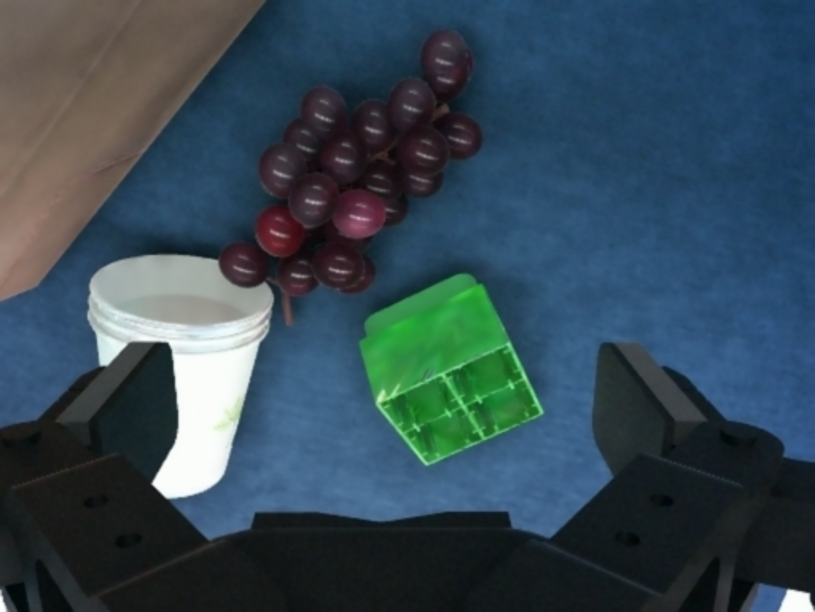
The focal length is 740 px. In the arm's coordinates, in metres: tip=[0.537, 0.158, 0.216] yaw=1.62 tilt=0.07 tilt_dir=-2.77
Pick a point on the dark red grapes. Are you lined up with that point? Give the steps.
Dark red grapes: at (406, 168)
Spot straight below the gripper: (400, 231)
Offset right in the picture ≈ 0.003 m
Offset up in the picture ≈ 0.033 m
Picture right, in the arm's axes = (cos(yaw), sin(yaw)) = (cos(1.62), sin(1.62)) = (-0.049, 0.999)
Picture up, in the arm's axes = (-sin(yaw), cos(yaw)) = (-0.999, -0.049)
Move = offset right × picture right + offset up × picture up = 0.003 × (-0.049, 0.999) + 0.033 × (-0.999, -0.049) = (-0.033, 0.001) m
New position = tip + move = (0.537, 0.158) + (-0.033, 0.001) = (0.504, 0.159) m
Length of the move = √((-0.033)² + 0.001²) = 0.033 m
Lined up (within 0.02 m)? 0.033 ≥ 0.02, so no
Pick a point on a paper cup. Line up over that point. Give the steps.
Paper cup: at (139, 294)
Spot straight below the gripper: (400, 231)
Offset right in the picture ≈ -0.121 m
Offset up in the picture ≈ -0.027 m
Picture right, in the arm's axes = (cos(yaw), sin(yaw)) = (cos(1.62), sin(1.62)) = (-0.049, 0.999)
Picture up, in the arm's axes = (-sin(yaw), cos(yaw)) = (-0.999, -0.049)
Move = offset right × picture right + offset up × picture up = -0.121 × (-0.049, 0.999) + (-0.027) × (-0.999, -0.049) = (0.033, -0.120) m
New position = tip + move = (0.537, 0.158) + (0.033, -0.120) = (0.570, 0.038) m
Length of the move = √(0.033² + (-0.120)²) = 0.124 m
Already lined up (within 0.02 m)? 0.124 ≥ 0.02, so no
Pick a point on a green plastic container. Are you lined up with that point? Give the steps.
Green plastic container: at (467, 353)
Spot straight below the gripper: (400, 231)
Offset right in the picture ≈ 0.029 m
Offset up in the picture ≈ -0.042 m
Picture right, in the arm's axes = (cos(yaw), sin(yaw)) = (cos(1.62), sin(1.62)) = (-0.049, 0.999)
Picture up, in the arm's axes = (-sin(yaw), cos(yaw)) = (-0.999, -0.049)
Move = offset right × picture right + offset up × picture up = 0.029 × (-0.049, 0.999) + (-0.042) × (-0.999, -0.049) = (0.041, 0.031) m
New position = tip + move = (0.537, 0.158) + (0.041, 0.031) = (0.578, 0.189) m
Length of the move = √(0.041² + 0.031²) = 0.051 m
Lined up (within 0.02 m)? 0.051 ≥ 0.02, so no
